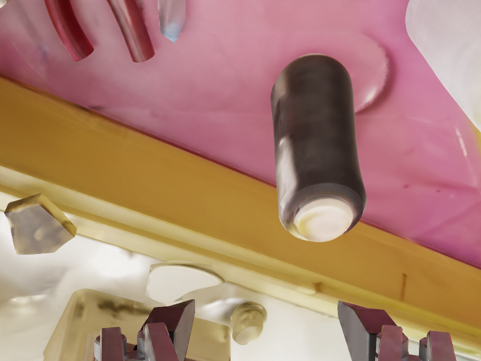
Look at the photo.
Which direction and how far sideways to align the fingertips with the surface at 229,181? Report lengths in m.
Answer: left 0.022 m
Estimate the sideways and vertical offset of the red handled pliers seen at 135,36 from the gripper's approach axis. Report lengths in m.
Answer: left 0.070 m, up 0.132 m
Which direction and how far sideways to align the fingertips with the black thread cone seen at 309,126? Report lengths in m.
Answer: right 0.023 m
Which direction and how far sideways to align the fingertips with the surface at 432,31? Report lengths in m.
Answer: right 0.081 m
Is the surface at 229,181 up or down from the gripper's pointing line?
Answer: up
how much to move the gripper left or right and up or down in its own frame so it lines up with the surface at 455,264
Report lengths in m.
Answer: right 0.159 m, down 0.023 m
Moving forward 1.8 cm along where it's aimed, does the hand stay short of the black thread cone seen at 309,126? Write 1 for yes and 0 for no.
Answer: 1
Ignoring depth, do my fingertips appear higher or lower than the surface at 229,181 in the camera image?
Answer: lower
